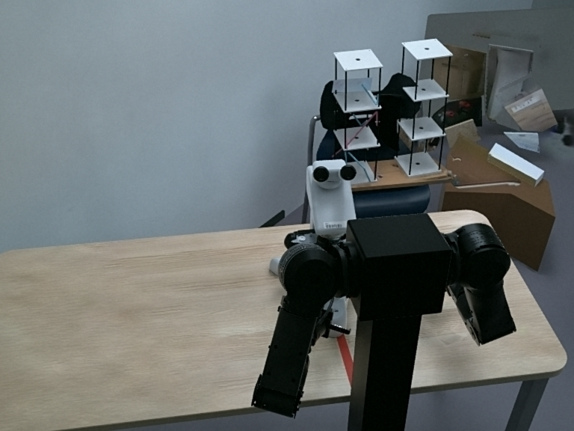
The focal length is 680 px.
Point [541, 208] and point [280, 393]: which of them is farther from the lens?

point [541, 208]

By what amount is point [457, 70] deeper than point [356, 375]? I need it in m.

1.97

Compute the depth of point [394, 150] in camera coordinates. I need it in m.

2.80

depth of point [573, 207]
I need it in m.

3.25

